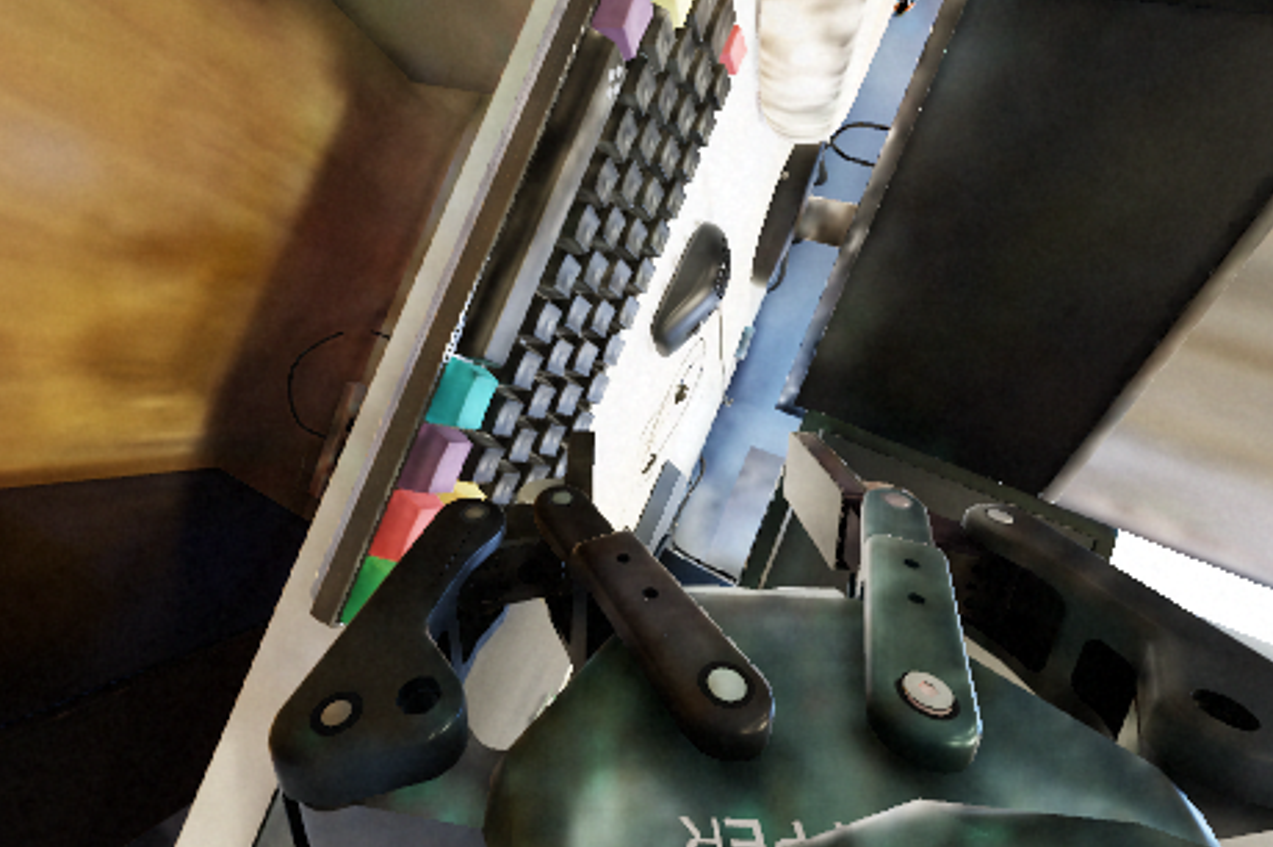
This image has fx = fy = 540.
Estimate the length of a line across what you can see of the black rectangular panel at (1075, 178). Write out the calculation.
Actual size ≈ 38.3 cm
Opposite edges: (919, 56), (1220, 292)
Size in pixels = √((1220 − 919)² + (292 − 56)²) = 382 px
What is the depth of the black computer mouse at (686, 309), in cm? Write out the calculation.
Actual size ≈ 10.9 cm
Opposite edges: (664, 357), (724, 230)
Size in pixels = √((724 − 664)² + (357 − 230)²) = 140 px
Distance from the camera = focal length × actual size ÷ size in pixels = 540 × 10.9 ÷ 140 = 42.0 cm
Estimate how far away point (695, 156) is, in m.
0.251
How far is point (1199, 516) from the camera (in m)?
0.661
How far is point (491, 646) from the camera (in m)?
0.343
